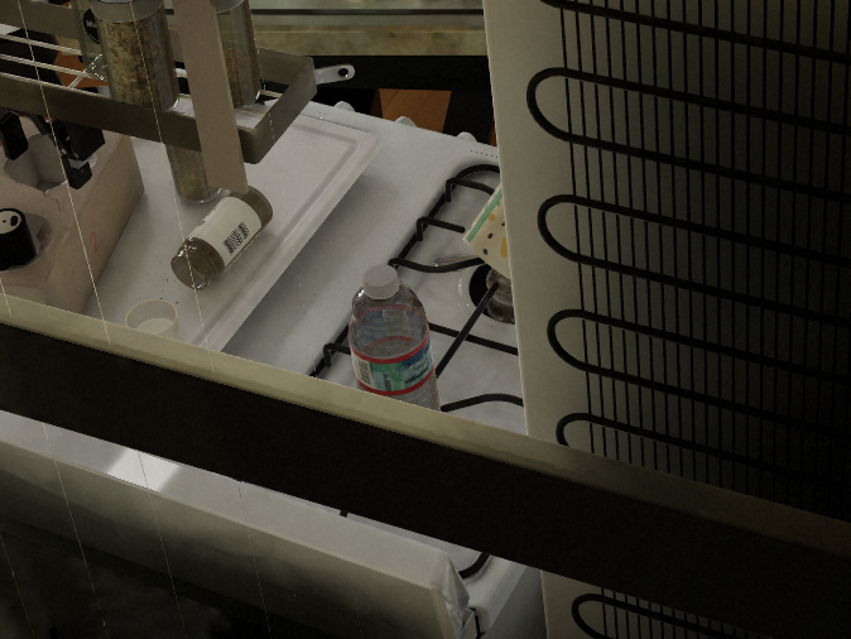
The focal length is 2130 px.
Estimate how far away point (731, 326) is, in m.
1.29
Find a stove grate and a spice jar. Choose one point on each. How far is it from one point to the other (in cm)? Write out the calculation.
Stove grate: pixel (447, 197), depth ≈ 198.1 cm
Spice jar: pixel (120, 57), depth ≈ 129.8 cm
Gap across the image ≈ 23.3 cm
Depth gap = 198.1 − 129.8 = 68.3 cm
Total distance = √(gap across the image² + depth gap²) = √(23.3² + 68.3²) = 72.2 cm
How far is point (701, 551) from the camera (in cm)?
132.9
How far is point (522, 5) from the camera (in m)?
1.20
